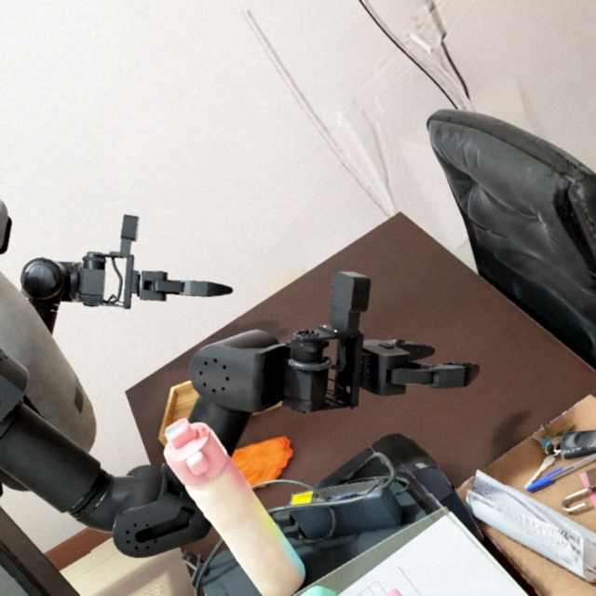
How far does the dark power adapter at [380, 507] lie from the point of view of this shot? 1.34 metres
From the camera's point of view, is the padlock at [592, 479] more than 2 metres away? Nope
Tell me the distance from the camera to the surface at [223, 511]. 1.28 metres
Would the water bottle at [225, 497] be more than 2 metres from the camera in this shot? Nope
